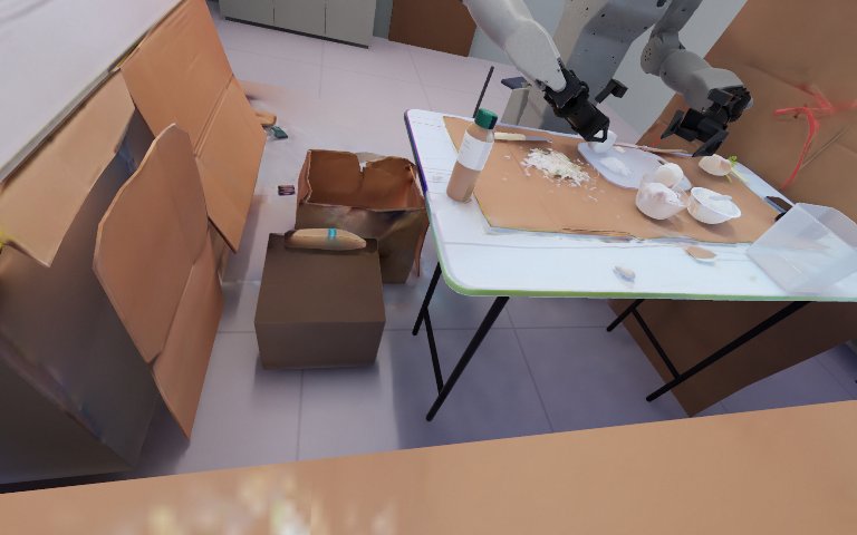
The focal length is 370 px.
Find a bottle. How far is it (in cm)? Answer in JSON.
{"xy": [478, 142], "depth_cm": 60.6}
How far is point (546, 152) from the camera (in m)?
0.934
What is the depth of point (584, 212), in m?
0.777
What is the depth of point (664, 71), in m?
1.179
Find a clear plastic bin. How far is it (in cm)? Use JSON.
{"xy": [787, 255], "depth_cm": 74.7}
